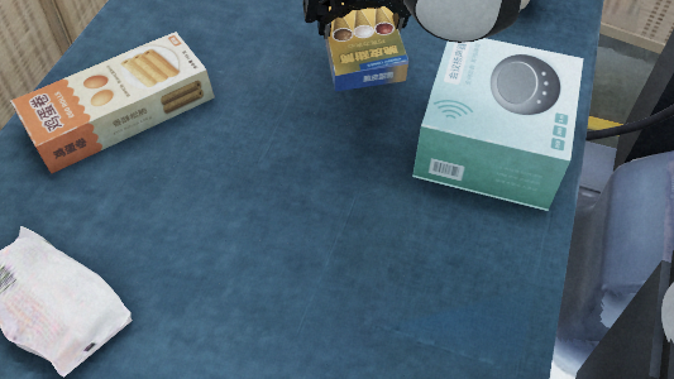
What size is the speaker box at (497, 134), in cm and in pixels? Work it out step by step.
Physical span ≈ 18.6 cm
Edges: (482, 194), (520, 45)
Span in pixels = √((520 − 482)² + (194 − 45)²) = 154 px
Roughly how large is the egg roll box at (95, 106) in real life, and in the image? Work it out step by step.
Physical span ≈ 21.9 cm
Edges: (30, 137), (198, 59)
Span in pixels = √((198 − 30)² + (137 − 59)²) = 185 px
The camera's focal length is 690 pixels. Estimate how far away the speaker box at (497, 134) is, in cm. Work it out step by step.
Depth = focal length × physical span / span in pixels = 690 × 18.6 / 154 = 83.3 cm
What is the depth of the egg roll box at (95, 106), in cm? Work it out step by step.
Depth = focal length × physical span / span in pixels = 690 × 21.9 / 185 = 81.7 cm
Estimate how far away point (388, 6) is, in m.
0.777
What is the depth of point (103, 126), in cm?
82.9
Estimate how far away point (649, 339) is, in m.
0.720
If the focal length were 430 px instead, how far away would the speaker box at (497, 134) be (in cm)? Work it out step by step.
Depth = focal length × physical span / span in pixels = 430 × 18.6 / 154 = 51.9 cm
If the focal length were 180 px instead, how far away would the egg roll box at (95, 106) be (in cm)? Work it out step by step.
Depth = focal length × physical span / span in pixels = 180 × 21.9 / 185 = 21.3 cm
